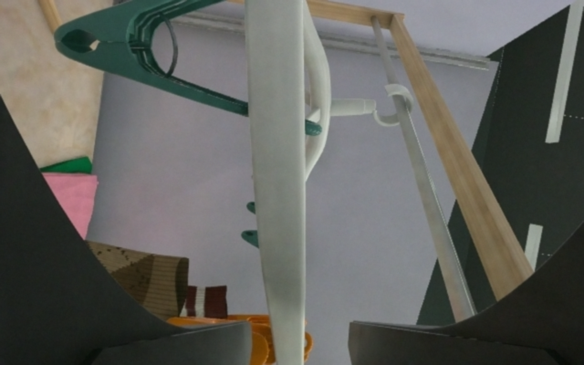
* **the wooden rack at pixel (495, 242) horizontal offset from tool tip (millimeters; use signs: + is right):** 113
* **distance, fingertips to the spot at pixel (477, 242) (millimeters):** 137
* **gripper advance needed to reach the wooden rack at pixel (495, 242) (millimeters):** 64
* **required lateral move for the spot at pixel (451, 151):** right
* **the spot at pixel (160, 280) sideways correction (millimeters; use signs: + is right):** -69
